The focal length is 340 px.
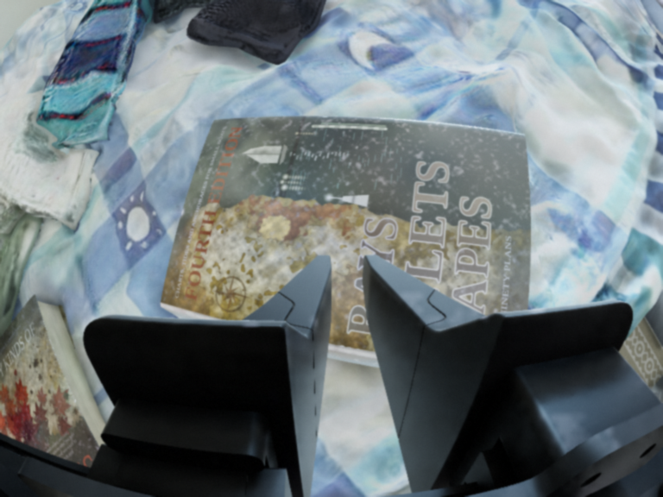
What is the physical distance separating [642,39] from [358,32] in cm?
42.2

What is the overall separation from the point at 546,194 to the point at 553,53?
203 millimetres

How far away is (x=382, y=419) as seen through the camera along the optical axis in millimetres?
213

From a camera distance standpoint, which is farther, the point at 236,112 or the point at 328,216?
the point at 236,112

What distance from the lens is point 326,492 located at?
200mm

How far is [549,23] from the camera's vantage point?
0.295m

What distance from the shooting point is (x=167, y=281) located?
228 millimetres

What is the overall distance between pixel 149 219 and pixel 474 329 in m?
0.321

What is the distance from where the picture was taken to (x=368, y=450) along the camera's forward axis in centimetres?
20.9

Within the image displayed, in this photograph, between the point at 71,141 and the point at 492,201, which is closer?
the point at 492,201

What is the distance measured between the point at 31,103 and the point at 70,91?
9.5 cm

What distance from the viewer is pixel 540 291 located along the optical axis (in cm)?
22.1

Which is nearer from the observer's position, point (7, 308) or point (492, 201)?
point (492, 201)

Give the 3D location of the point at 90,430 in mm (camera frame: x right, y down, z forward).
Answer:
(-210, 158, 216)

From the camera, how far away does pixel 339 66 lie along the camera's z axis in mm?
317

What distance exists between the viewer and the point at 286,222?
21.9cm

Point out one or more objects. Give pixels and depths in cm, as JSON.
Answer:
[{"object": "teal striped cloth", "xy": [104, 34], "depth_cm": 34.2}]

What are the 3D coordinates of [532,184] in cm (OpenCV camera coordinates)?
(17.0, -5.5, 25.2)
